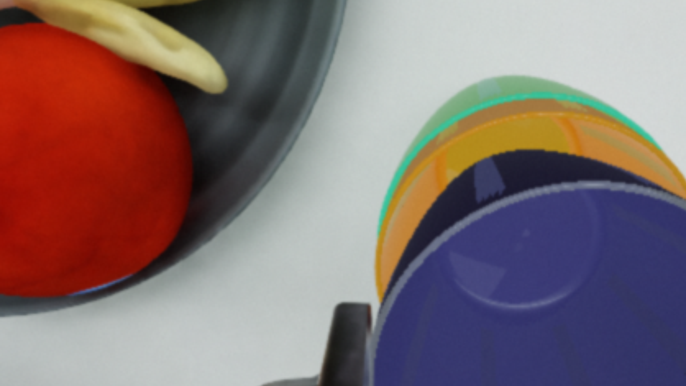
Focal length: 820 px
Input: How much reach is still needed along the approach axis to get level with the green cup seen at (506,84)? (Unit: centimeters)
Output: Around 5.4 centimeters forward.
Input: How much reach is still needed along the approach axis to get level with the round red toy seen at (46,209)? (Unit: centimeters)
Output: Around 3.9 centimeters forward.
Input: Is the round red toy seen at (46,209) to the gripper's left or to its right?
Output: Confirmed: left.
